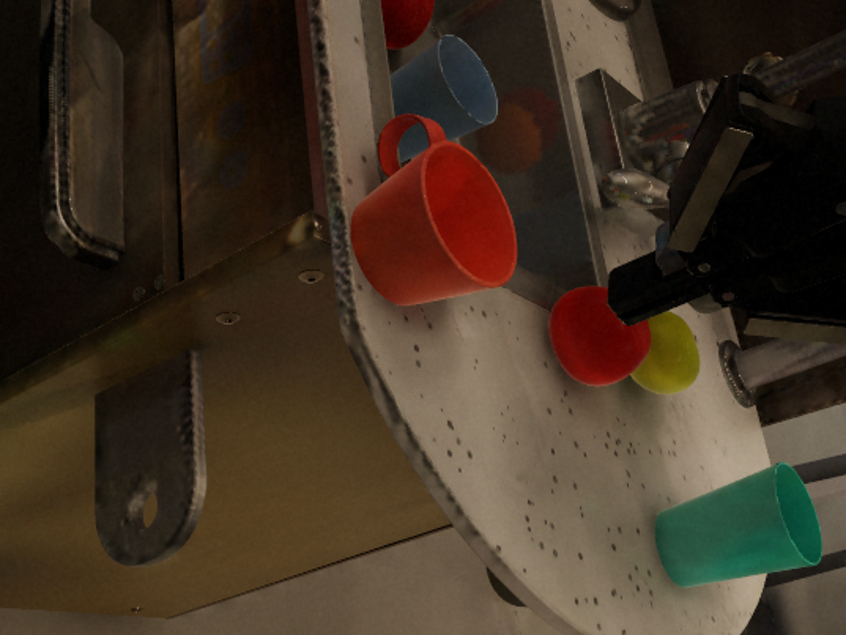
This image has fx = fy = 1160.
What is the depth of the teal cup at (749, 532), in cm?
55.9
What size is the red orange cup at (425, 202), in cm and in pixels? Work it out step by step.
Real size ≈ 7.5 cm
Opposite edges: (408, 113), (445, 298)
Size in pixels = √((445 − 408)² + (298 − 113)²) = 189 px
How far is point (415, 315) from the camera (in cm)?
45.3
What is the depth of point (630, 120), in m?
0.655
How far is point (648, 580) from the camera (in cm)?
53.2
